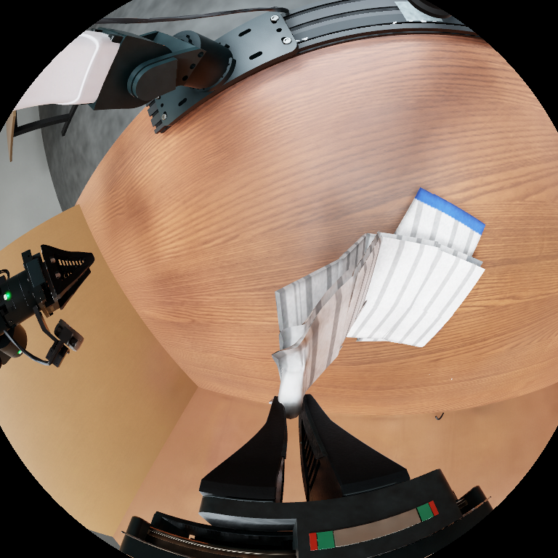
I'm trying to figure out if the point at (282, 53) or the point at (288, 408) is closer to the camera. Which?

The point at (288, 408)

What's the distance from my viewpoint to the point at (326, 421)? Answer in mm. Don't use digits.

Seventy-eight millimetres

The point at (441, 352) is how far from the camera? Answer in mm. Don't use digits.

Two hundred ninety millimetres

